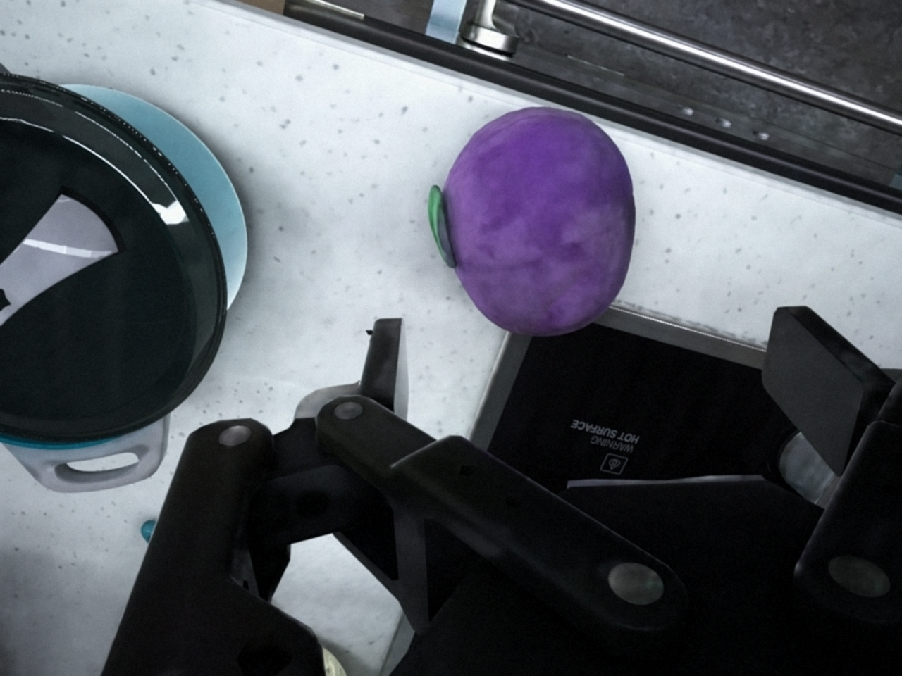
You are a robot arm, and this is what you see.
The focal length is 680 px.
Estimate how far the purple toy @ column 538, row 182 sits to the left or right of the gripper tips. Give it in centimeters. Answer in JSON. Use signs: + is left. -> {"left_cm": 0.4}
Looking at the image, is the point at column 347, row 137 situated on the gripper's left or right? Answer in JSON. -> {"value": "left"}
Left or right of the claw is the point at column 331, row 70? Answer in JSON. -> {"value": "left"}
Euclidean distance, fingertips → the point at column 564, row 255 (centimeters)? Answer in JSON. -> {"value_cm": 5.4}
